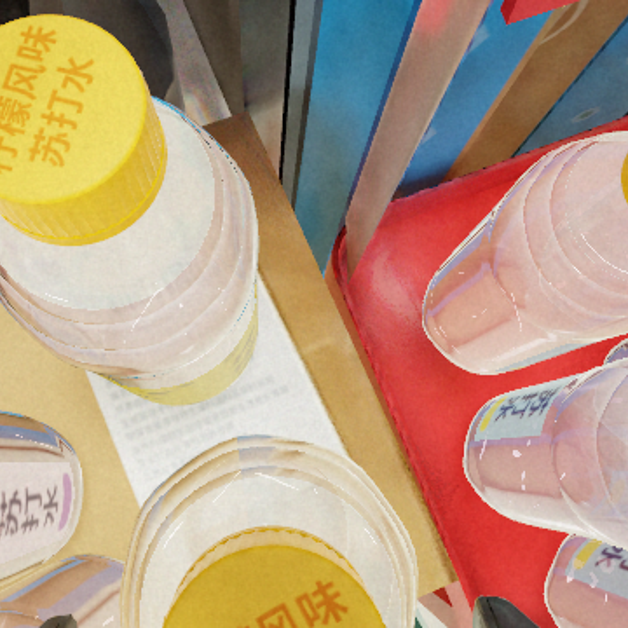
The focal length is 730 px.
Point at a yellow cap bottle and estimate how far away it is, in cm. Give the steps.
Pixel: (522, 297)
Edges: (505, 195), (617, 336)
Size in pixels = √((617 − 505)² + (336 − 195)²) = 180 px
Real size ≈ 5.6 cm
Depth = focal length × real size / size in pixels = 730 × 5.6 / 180 = 22.7 cm
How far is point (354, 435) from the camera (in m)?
0.291
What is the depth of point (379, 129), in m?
0.251
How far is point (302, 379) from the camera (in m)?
0.295
